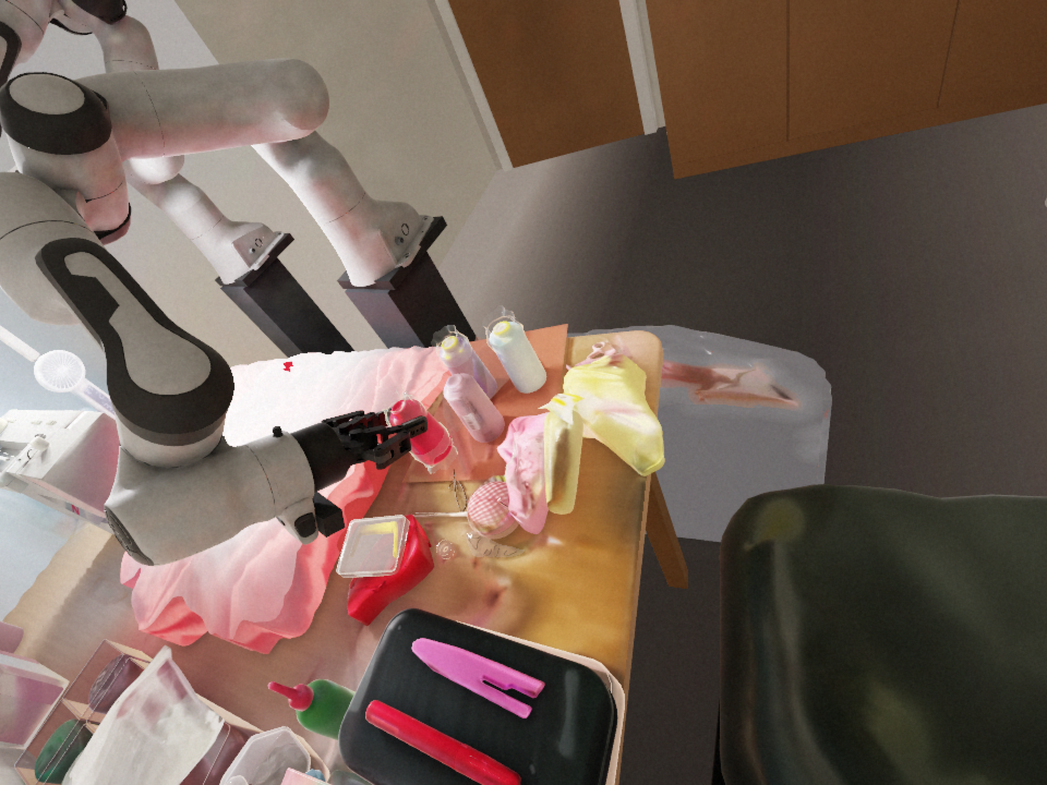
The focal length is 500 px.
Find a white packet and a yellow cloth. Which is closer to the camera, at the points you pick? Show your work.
White packet: pixel (155, 720), depth ≈ 56.7 cm
Yellow cloth: pixel (614, 410), depth ≈ 64.0 cm
Depths: 56.7 < 64.0
Closer: white packet
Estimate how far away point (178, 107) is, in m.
0.695
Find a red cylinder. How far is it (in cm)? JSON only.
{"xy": [444, 454], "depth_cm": 69.3}
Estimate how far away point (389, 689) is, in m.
0.473
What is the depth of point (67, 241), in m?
0.499
